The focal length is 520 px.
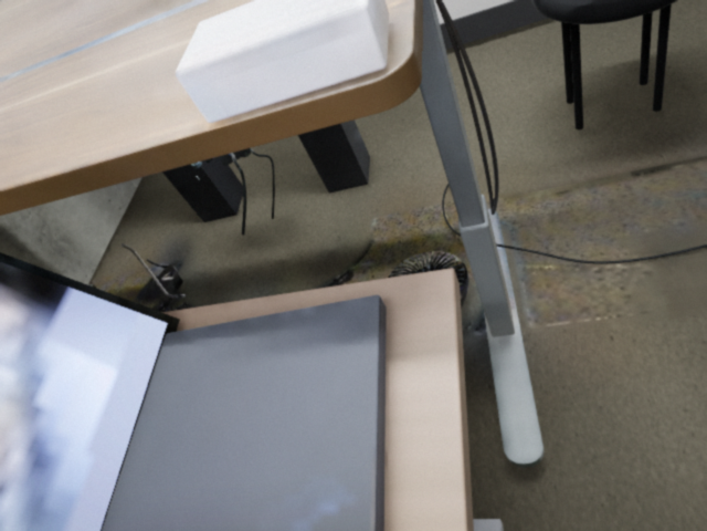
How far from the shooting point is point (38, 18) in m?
0.831

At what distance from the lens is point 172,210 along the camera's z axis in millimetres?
2030

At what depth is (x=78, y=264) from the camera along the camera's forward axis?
6.141 ft

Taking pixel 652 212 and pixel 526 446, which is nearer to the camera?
pixel 526 446

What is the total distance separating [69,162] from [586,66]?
169.1 centimetres

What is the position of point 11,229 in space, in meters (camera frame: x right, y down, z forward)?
(-1.093, -0.115, 1.649)

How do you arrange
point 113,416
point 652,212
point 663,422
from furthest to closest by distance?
point 652,212 > point 663,422 > point 113,416

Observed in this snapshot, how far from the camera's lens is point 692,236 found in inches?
46.26

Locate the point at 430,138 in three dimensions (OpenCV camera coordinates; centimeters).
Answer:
(25.8, -42.5, 173.5)

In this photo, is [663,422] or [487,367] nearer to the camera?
[663,422]

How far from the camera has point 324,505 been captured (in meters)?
0.331

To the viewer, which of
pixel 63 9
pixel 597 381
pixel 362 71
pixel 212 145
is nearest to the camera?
pixel 362 71

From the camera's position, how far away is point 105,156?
41.2 centimetres

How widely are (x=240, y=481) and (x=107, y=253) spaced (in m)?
1.871

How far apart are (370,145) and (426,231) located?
1.664ft

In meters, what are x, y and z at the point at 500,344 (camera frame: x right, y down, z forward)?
(0.318, 0.170, 1.113)

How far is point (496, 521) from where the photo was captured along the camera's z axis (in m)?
0.910

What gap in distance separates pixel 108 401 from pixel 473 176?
590 millimetres

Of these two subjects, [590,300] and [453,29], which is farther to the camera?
[590,300]

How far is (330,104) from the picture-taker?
35.3 centimetres

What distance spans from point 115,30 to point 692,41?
167.6 centimetres

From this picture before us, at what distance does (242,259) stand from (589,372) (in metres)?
1.084

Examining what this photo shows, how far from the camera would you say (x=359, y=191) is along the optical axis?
1.694 metres
